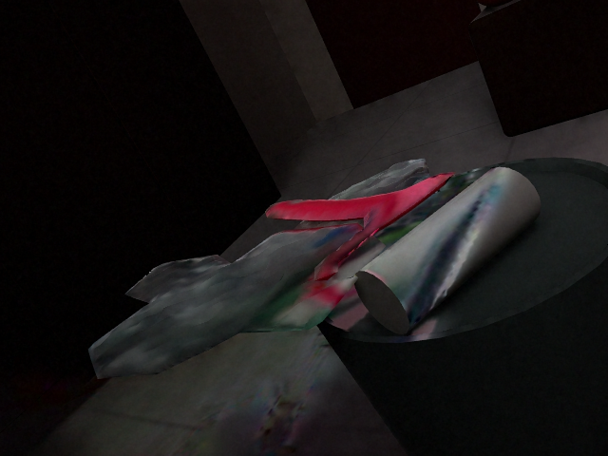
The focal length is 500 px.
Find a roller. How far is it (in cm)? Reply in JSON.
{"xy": [394, 279], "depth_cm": 25.7}
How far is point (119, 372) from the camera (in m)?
0.319
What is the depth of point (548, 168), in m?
0.373
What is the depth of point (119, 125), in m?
1.432
